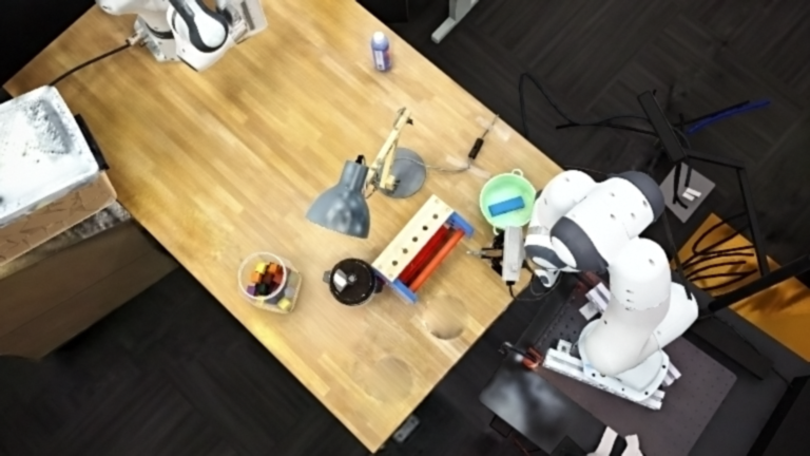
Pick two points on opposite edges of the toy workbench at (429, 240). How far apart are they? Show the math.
Real span ≈ 25.5 cm
Edges: (390, 286), (454, 212)
Span in the image = √((454 - 390)² + (286 - 212)²) = 98 px
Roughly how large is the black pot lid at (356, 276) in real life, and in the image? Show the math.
Real span ≈ 12.3 cm
Edges: (335, 298), (369, 264)
Span in the image = √((369 - 335)² + (298 - 264)²) = 48 px
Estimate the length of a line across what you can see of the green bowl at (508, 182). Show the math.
Real span ≈ 15.2 cm
Edges: (483, 213), (533, 188)
Span in the image = √((533 - 483)² + (213 - 188)²) = 56 px
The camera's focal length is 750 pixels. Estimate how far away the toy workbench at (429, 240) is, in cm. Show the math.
Depth = focal length · real span / span in the image = 750 · 25.5 / 98 = 195.2 cm
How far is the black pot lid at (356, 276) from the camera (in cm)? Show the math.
Depth = focal length · real span / span in the image = 750 · 12.3 / 48 = 192.2 cm
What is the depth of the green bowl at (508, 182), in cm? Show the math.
Depth = focal length · real span / span in the image = 750 · 15.2 / 56 = 203.6 cm
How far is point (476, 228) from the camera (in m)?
2.065
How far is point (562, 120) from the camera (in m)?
2.952
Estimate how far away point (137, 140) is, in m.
2.178
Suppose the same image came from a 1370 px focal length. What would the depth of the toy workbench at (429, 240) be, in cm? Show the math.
Depth = focal length · real span / span in the image = 1370 · 25.5 / 98 = 356.5 cm
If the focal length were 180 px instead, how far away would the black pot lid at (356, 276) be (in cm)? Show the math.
Depth = focal length · real span / span in the image = 180 · 12.3 / 48 = 46.1 cm
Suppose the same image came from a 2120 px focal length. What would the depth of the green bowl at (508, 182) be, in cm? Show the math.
Depth = focal length · real span / span in the image = 2120 · 15.2 / 56 = 575.4 cm
